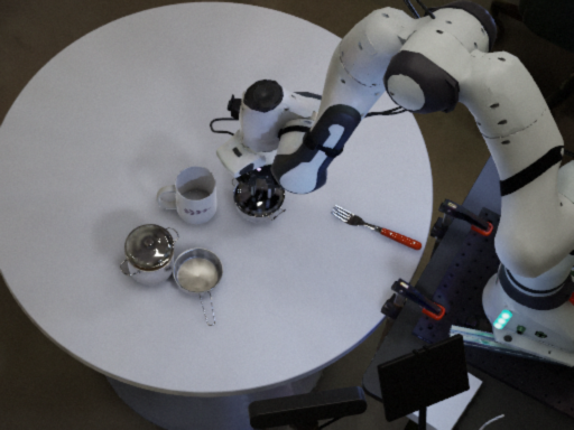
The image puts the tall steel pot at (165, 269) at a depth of 2.6 meters.
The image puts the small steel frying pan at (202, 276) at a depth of 2.6 meters.
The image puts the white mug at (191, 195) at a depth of 2.7 meters.
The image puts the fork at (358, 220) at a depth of 2.7 meters.
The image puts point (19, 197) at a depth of 2.7 meters.
